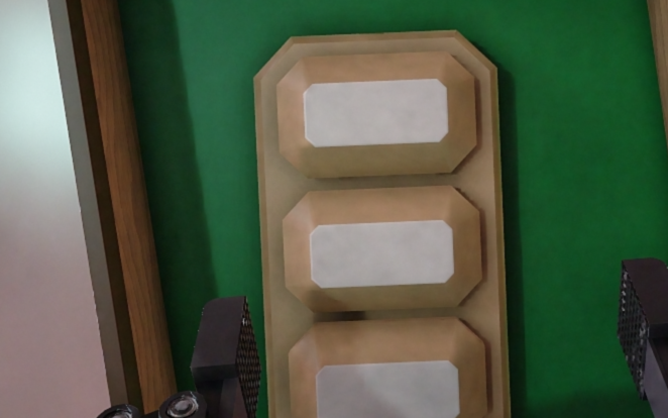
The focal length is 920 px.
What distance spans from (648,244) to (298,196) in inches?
3.42

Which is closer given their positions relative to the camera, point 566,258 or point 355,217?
point 355,217

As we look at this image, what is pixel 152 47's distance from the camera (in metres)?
0.227

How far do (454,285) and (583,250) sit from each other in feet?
0.141

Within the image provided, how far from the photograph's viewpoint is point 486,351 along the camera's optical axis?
210 millimetres

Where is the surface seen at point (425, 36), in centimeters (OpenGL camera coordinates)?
(2.1, 3.9, -20.7)

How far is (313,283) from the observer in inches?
7.81

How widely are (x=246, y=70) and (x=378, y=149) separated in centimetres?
4.8

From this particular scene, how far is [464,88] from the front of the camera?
0.199 metres

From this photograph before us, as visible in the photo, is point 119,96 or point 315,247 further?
point 119,96

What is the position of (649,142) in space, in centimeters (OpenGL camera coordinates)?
(7.7, 1.6, -22.1)

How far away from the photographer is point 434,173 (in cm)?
20.4

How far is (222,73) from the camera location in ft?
0.742

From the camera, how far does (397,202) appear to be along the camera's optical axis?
0.201 metres

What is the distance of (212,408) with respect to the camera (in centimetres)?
15.4

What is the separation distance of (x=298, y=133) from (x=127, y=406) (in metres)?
0.071

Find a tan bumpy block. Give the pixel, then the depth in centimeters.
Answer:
(388, 245), 19.6 centimeters
